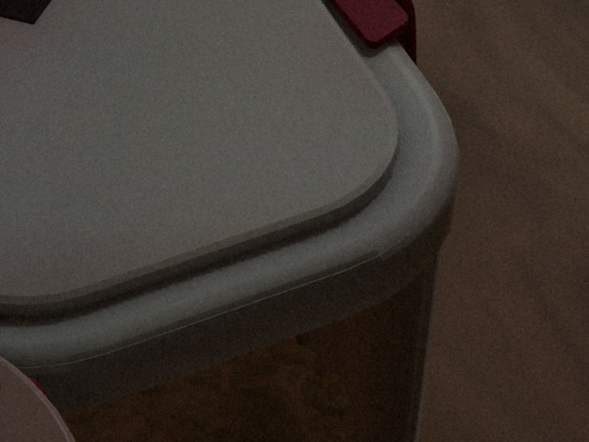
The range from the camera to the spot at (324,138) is 0.358 m.
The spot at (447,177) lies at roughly 0.357 m from the camera.
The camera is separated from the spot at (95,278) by 0.333 m.
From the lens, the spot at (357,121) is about 0.361 m away.
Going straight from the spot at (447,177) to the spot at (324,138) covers 0.025 m.
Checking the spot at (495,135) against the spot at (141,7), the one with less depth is the spot at (141,7).
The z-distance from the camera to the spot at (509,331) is 0.513 m.
